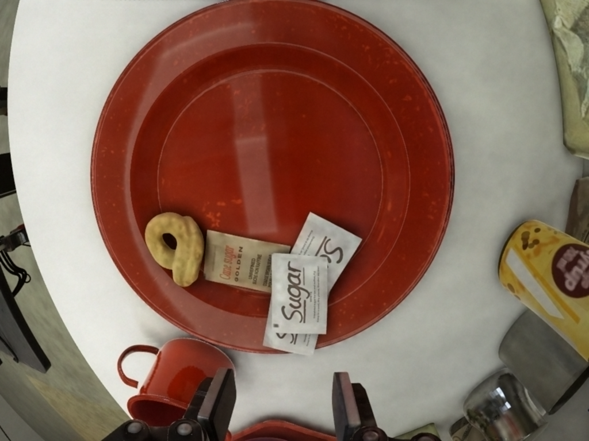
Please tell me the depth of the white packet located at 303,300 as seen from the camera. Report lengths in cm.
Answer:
~18.1cm
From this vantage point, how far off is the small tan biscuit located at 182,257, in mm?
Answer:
~163mm
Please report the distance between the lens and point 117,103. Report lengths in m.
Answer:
~0.134m
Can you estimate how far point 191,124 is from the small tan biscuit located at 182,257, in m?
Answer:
~0.090m
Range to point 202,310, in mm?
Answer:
~186mm
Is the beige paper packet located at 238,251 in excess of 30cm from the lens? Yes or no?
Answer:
no
